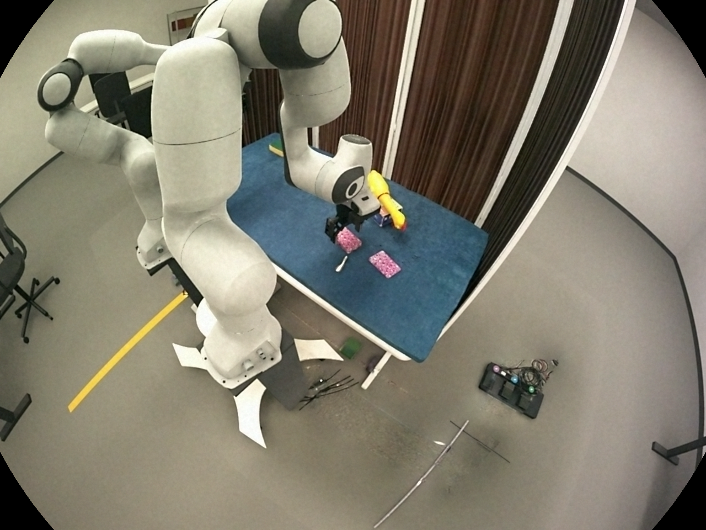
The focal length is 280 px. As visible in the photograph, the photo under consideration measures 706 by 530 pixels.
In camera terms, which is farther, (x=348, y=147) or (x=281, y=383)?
(x=281, y=383)

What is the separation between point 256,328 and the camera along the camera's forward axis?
0.528m

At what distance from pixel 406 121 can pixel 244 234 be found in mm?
986

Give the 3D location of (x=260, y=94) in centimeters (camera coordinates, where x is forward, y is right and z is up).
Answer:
(116.9, -47.3, 87.5)

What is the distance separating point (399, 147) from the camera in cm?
117.7

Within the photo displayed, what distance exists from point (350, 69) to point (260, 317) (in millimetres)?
1125

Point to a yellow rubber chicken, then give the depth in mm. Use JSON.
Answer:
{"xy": [375, 183], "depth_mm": 930}

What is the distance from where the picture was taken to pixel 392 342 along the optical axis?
0.688 m

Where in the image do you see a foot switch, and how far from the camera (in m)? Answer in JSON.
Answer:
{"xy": [499, 388], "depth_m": 1.266}

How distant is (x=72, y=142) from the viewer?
347mm

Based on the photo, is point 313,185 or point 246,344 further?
point 313,185

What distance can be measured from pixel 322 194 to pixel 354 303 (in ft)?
1.029

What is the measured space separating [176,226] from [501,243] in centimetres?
84.6

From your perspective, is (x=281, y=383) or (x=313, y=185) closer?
(x=313, y=185)

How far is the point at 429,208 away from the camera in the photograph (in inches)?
40.60

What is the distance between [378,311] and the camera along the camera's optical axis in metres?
0.739

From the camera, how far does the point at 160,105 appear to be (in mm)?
192

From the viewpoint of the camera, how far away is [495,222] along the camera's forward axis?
932mm

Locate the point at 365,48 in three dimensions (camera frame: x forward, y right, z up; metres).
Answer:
(0.901, 0.054, 0.900)
